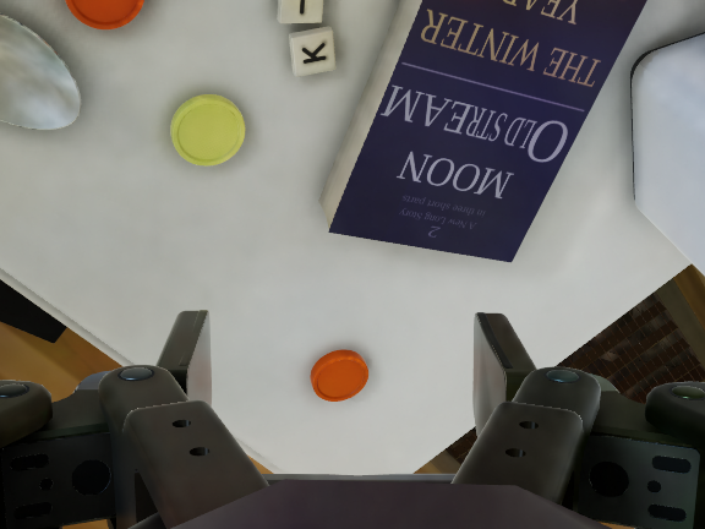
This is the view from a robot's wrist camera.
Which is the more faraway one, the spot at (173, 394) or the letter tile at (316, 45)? letter tile at (316, 45)
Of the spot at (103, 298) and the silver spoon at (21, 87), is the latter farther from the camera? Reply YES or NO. NO
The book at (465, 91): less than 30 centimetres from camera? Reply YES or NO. NO
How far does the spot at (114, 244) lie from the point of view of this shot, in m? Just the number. 0.468
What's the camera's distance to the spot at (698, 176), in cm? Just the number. 46.2
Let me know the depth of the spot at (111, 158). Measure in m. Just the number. 0.443
